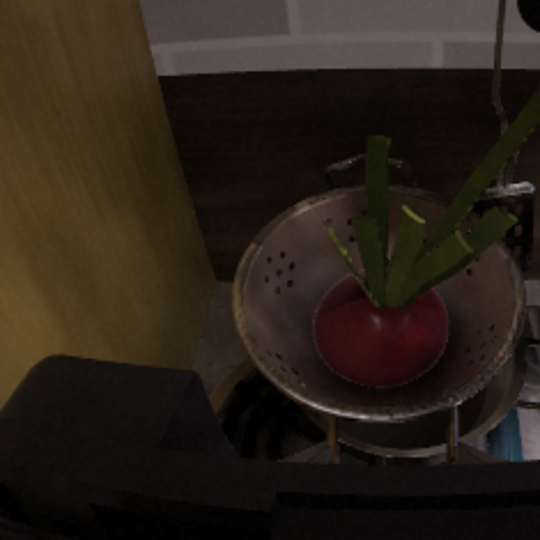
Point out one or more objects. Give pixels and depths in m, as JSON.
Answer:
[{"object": "onion", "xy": [375, 309], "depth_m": 0.180}]

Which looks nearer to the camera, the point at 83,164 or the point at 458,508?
the point at 458,508

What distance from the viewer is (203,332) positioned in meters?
0.302

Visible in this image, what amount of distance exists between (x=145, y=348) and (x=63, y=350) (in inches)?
2.63

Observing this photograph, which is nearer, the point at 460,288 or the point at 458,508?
the point at 458,508

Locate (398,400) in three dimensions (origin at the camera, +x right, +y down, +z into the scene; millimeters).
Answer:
(41, 44, 173)

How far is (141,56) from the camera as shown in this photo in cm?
21.2

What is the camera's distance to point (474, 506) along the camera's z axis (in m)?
0.037

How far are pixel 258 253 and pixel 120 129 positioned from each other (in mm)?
72

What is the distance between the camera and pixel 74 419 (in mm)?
49

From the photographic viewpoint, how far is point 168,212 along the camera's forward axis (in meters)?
0.254

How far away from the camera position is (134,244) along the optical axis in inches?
8.66

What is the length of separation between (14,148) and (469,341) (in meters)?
0.158

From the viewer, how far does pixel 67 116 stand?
0.165 metres

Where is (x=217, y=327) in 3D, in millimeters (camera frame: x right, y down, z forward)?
(-29, 32, 303)

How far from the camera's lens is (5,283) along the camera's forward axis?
13.7 centimetres

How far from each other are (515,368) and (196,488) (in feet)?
0.636

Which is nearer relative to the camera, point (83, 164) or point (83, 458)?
point (83, 458)
